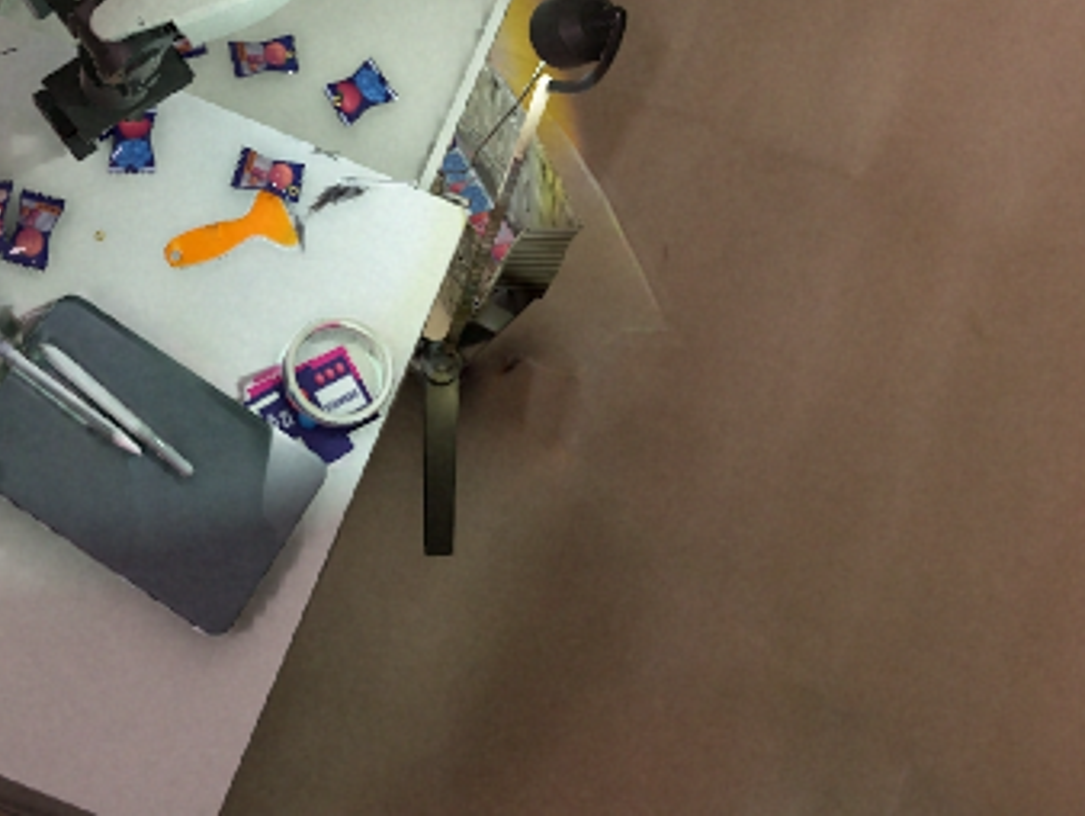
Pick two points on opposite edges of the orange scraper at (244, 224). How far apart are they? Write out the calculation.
Real span ≈ 10.2 cm
Endpoints: (170, 239), (288, 216)
Span in pixels = sqrt((288 - 170)^2 + (239 - 216)^2) = 120 px
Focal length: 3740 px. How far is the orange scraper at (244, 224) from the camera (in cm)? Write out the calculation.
Depth = focal length * real span / span in pixels = 3740 * 10.2 / 120 = 317.9 cm
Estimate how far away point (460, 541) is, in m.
3.908
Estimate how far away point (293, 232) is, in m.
3.195
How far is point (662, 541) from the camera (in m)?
3.945
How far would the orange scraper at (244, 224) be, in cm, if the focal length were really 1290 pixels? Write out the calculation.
Depth = focal length * real span / span in pixels = 1290 * 10.2 / 120 = 109.6 cm
